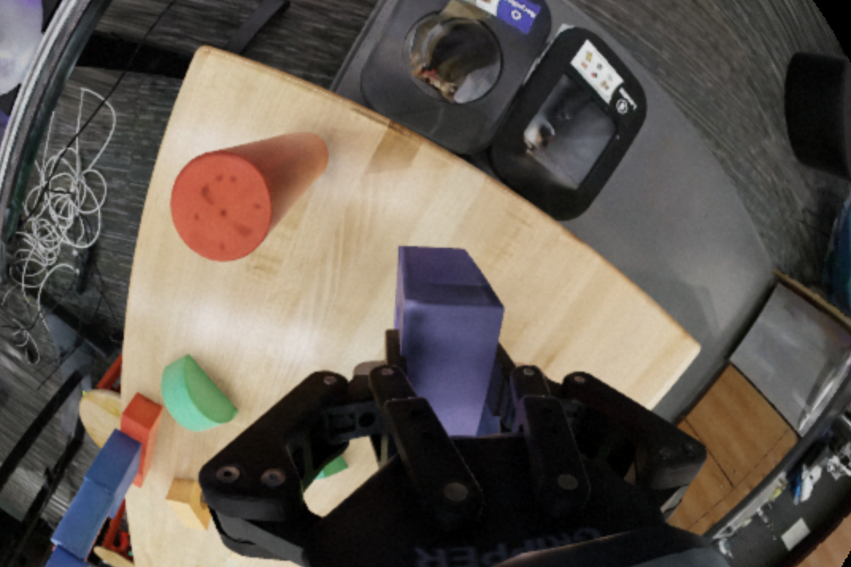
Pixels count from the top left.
Which direction, left or right, aligns the end effector with the green half round block at (204, 410)? left
How much approach distance remains between the fingertips and the green half round block at (204, 410)? No need to be exact. Say it as you would aloud. eleven centimetres
on the wrist cam picture how far up or down is the green half round block at (204, 410) from where the fingers aim
No need to be exact. Say it as you would aloud. down twelve centimetres
